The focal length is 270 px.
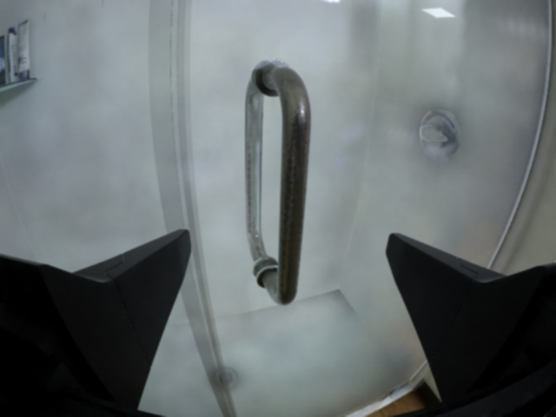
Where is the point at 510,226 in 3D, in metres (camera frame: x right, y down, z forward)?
(0.643, 0.049, 0.537)

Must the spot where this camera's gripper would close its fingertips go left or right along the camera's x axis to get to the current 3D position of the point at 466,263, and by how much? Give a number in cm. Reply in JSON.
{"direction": "right", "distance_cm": 5.6}

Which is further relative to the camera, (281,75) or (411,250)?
(281,75)

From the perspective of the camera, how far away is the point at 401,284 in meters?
0.095

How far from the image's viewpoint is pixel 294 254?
20.4 centimetres

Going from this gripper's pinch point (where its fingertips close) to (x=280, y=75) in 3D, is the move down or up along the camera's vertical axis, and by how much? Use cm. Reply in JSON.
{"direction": "up", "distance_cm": 10.3}

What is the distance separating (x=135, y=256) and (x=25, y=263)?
3.9cm

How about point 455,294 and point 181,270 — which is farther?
point 181,270

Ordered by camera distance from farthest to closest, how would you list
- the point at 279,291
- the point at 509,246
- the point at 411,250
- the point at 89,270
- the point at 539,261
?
the point at 509,246, the point at 539,261, the point at 279,291, the point at 411,250, the point at 89,270

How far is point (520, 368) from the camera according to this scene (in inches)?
1.42

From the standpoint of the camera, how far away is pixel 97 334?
0.157ft

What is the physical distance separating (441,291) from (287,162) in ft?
0.403

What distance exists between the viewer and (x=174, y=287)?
0.090 metres

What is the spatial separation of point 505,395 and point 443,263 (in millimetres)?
53

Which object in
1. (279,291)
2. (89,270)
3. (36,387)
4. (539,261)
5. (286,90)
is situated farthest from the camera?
(539,261)

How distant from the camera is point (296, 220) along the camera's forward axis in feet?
0.619

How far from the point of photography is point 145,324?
70 mm

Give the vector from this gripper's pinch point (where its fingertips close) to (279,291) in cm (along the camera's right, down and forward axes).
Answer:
(-0.4, 5.8, 11.7)

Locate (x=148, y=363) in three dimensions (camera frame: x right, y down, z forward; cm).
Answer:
(-4.2, 5.1, 6.9)

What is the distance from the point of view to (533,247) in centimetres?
46.5

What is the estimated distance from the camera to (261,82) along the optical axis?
0.625 feet

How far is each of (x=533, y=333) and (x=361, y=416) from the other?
1.181m

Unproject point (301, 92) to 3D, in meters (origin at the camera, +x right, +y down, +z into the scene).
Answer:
(0.015, -0.072, 0.154)

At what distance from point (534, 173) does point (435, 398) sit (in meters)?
0.937

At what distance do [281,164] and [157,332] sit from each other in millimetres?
129

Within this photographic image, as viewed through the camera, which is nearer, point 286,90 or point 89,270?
point 89,270

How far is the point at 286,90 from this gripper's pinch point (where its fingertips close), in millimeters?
99
